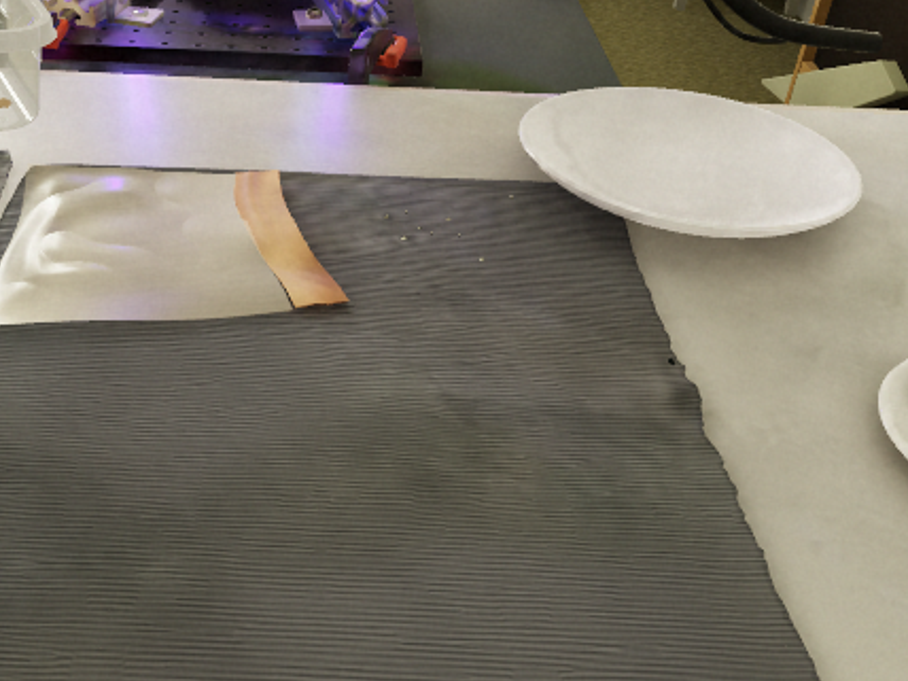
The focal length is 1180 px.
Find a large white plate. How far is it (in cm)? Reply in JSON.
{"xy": [609, 149], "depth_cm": 72.5}
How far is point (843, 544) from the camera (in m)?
0.454
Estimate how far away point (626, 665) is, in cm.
39.6
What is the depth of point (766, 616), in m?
0.417
